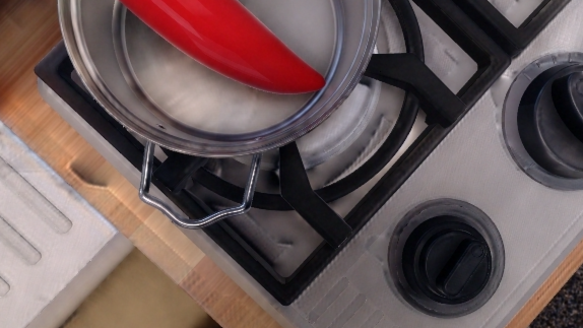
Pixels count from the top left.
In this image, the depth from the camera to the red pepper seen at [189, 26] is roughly 13.5 centimeters.
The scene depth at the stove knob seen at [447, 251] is 17.4 centimeters.
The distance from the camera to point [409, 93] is 17.7 centimeters.
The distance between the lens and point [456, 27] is 18.4 centimeters.
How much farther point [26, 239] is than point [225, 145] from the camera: 5.2 centimeters.
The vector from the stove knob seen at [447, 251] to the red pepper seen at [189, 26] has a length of 12.3 centimeters.
